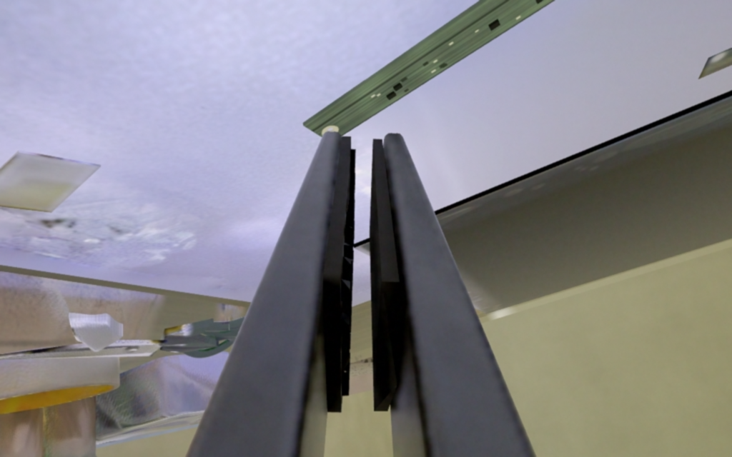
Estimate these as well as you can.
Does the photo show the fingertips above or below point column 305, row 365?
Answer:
Above
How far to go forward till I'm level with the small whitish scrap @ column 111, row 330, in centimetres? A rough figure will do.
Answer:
7
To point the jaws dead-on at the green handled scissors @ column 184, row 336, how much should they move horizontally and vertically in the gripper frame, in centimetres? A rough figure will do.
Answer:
11 to the left; 15 down
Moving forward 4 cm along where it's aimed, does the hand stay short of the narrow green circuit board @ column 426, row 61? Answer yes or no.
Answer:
No
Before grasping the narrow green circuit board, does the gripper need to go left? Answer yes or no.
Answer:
No
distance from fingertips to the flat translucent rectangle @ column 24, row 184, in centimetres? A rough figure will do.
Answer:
9
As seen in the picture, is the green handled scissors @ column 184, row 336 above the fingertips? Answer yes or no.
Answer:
No
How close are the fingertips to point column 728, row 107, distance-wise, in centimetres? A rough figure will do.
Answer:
16
